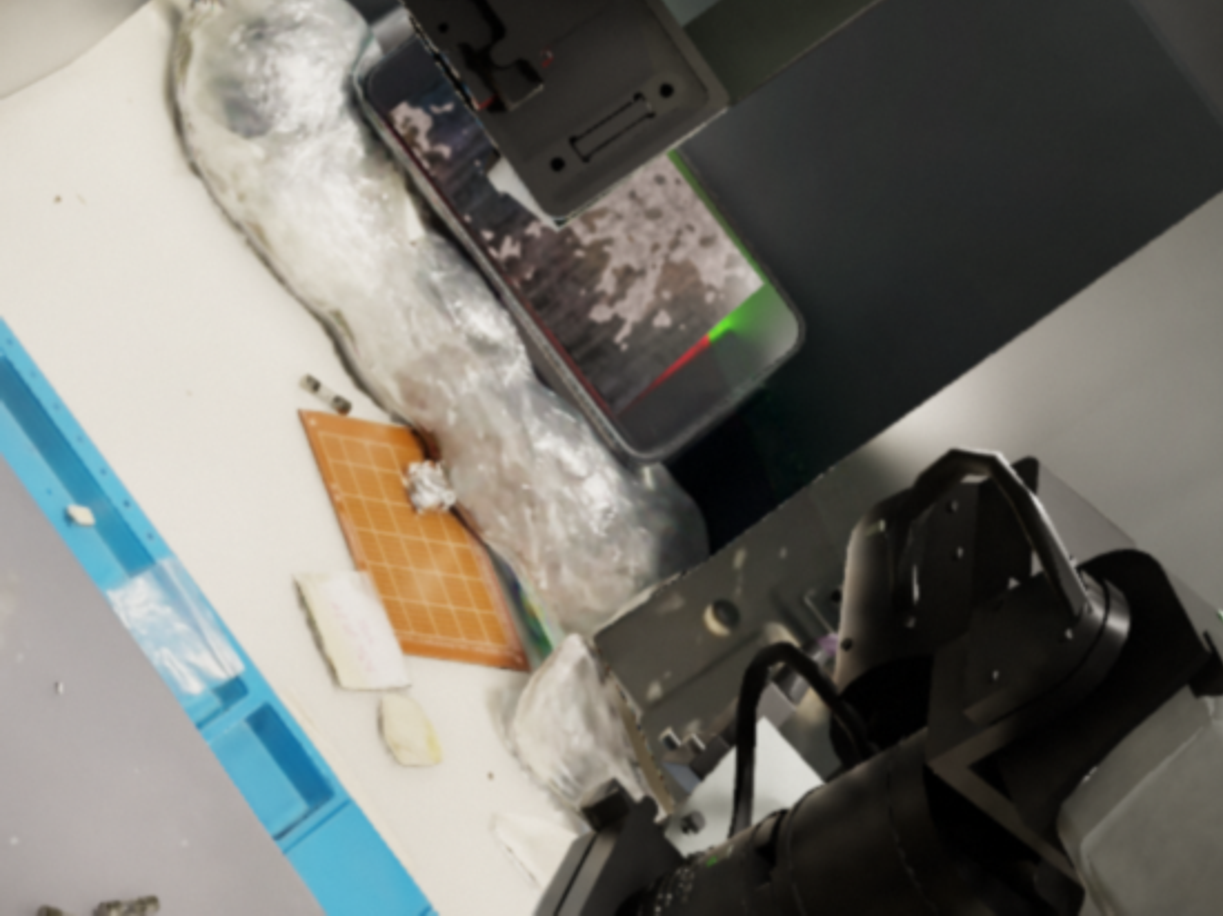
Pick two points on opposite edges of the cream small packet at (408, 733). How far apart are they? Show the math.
True size ≈ 2.6 cm
Opposite edges: (389, 694), (425, 766)
Size in the image = sqrt((425 - 389)^2 + (766 - 694)^2) = 80 px
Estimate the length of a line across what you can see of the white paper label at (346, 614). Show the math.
True size ≈ 4.3 cm
Opposite edges: (328, 571), (379, 691)
Size in the image = sqrt((379 - 328)^2 + (691 - 571)^2) = 130 px
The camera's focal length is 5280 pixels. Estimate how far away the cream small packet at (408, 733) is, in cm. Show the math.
Depth = focal length * true size / size in the image = 5280 * 2.6 / 80 = 171.6 cm
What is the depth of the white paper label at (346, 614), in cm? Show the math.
Depth = focal length * true size / size in the image = 5280 * 4.3 / 130 = 174.6 cm
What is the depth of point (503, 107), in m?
1.198
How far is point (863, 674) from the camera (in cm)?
126.3
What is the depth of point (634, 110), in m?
1.199
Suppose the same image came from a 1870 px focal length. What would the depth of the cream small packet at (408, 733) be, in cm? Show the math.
Depth = focal length * true size / size in the image = 1870 * 2.6 / 80 = 60.8 cm
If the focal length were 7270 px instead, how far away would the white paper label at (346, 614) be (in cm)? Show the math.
Depth = focal length * true size / size in the image = 7270 * 4.3 / 130 = 240.5 cm
